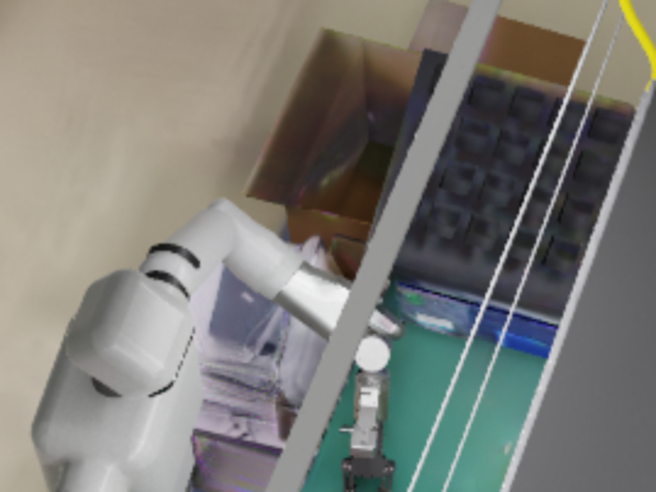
1. Depth reading at pixel (354,71)? Tell me briefly.
Maybe 17.1 ft.
2. What's the 3D distance pixel (354,71) to pixel (110,376)? Tell me briefly.
~5.6 ft
3. Relative to pixel (157,322), how far back does pixel (440,164) sit? Tell me briefly.
2.8 ft behind.
4. distance camera pixel (345,344)
Tell me briefly.
Roughly 11.2 ft.
5. What's the z-distance of pixel (245,417) from the camera? Tell me briefly.
I'd estimate 15.9 ft.
